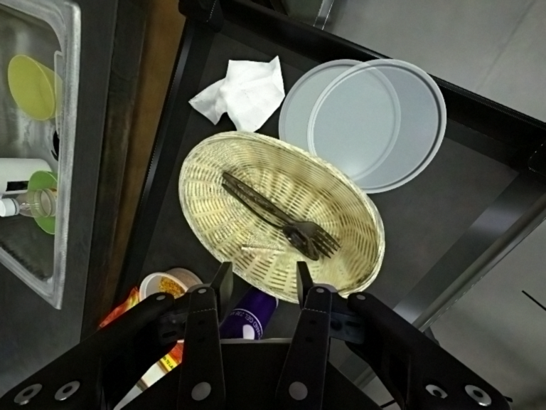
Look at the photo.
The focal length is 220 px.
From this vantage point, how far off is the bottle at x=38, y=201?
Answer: It's about 44.3 cm away.
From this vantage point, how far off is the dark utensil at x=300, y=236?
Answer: It's about 26.7 cm away.
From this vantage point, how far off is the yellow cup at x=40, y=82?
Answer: It's about 50.8 cm away.
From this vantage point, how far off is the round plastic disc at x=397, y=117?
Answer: It's about 20.0 cm away.
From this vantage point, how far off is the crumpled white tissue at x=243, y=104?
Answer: It's about 25.3 cm away.
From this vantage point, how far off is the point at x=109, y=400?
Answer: It's about 7.8 cm away.
